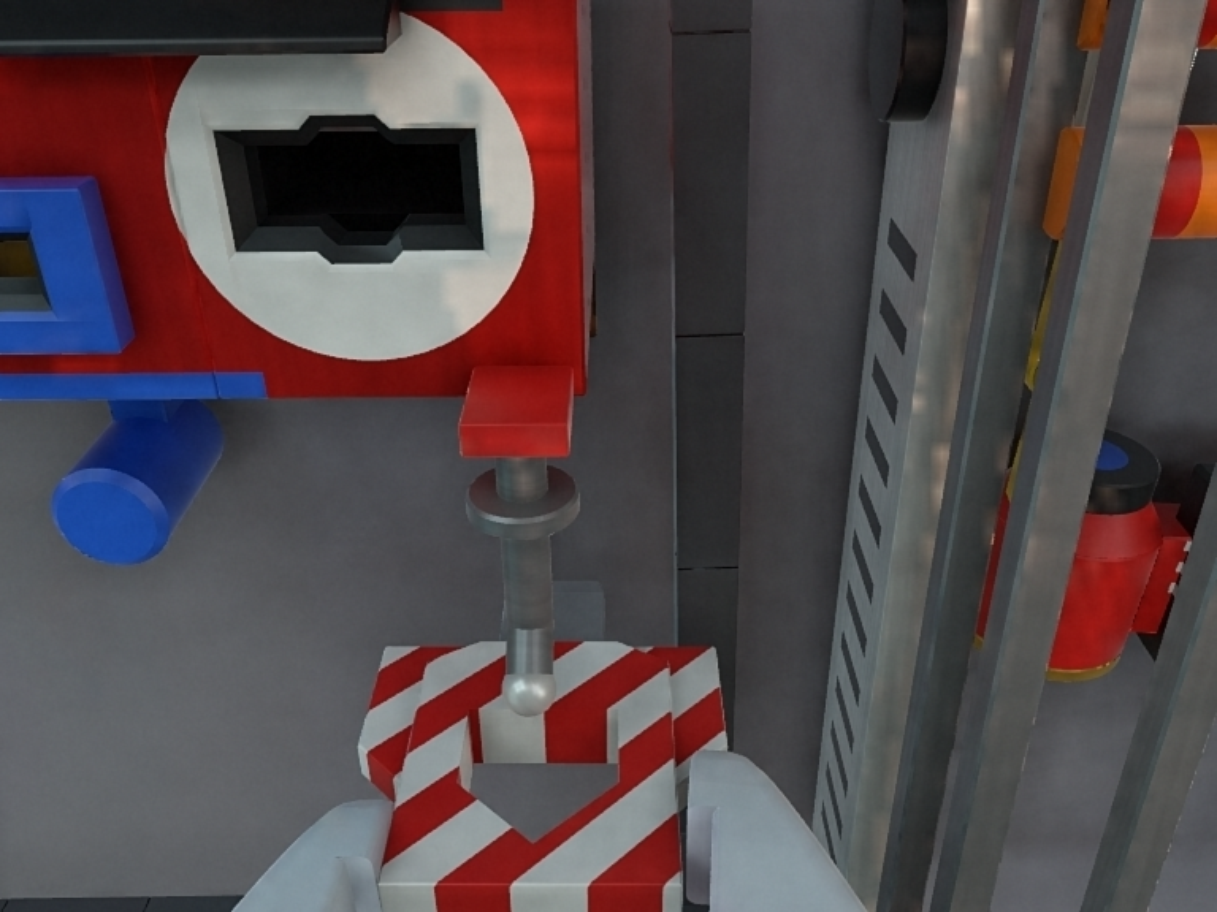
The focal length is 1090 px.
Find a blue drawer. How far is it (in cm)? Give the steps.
Position in the image: (162, 461)
Edge pixels: (90, 447), (190, 506)
Size in the image = √((190 − 90)² + (506 − 447)²) = 116 px
True size ≈ 1.2 cm
Depth = focal length × true size / size in the image = 1090 × 1.2 / 116 = 11.3 cm
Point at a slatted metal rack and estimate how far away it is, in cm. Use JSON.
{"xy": [976, 68], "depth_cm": 9.3}
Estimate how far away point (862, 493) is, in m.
0.132
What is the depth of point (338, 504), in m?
0.145
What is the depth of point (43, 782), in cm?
17.1
